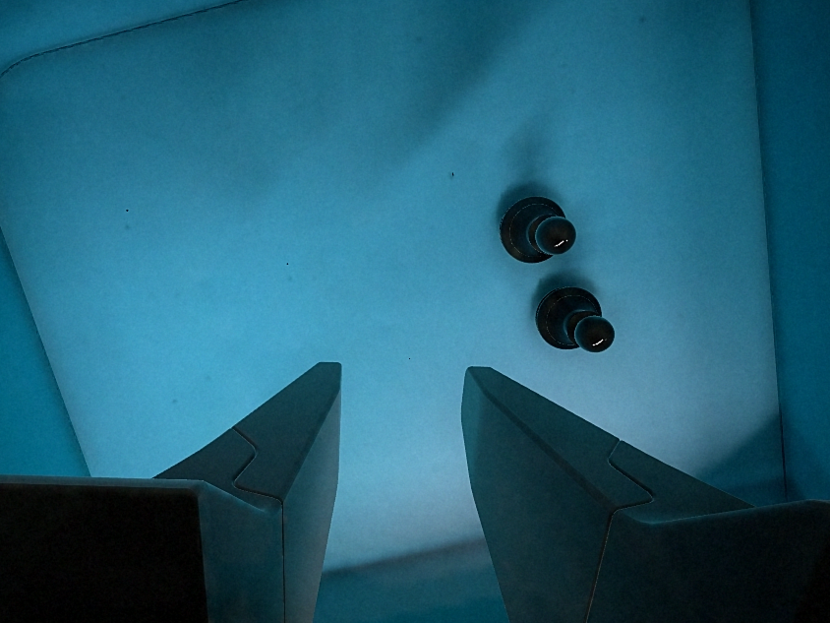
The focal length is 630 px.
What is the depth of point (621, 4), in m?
0.142
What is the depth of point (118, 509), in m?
0.036
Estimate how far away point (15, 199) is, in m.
0.154
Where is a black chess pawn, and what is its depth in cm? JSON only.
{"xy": [530, 243], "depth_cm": 14.4}
